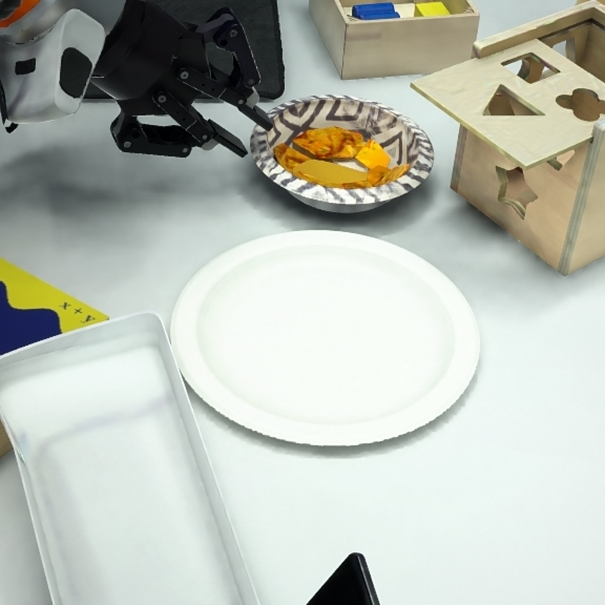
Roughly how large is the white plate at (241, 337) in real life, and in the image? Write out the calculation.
Actual span ~ 22.1 cm
Edge pixels: (170, 338), (479, 338)
Apparent span = 479 - 170 = 309 px
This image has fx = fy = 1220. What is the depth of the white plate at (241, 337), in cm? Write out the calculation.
Depth = focal length * actual span / apparent span = 1220 * 22.1 / 309 = 87.3 cm
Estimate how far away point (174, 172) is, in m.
1.02
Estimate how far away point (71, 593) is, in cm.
69.3
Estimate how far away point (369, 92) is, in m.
1.14
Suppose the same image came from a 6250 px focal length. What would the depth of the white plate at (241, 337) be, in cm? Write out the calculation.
Depth = focal length * actual span / apparent span = 6250 * 22.1 / 309 = 447.0 cm
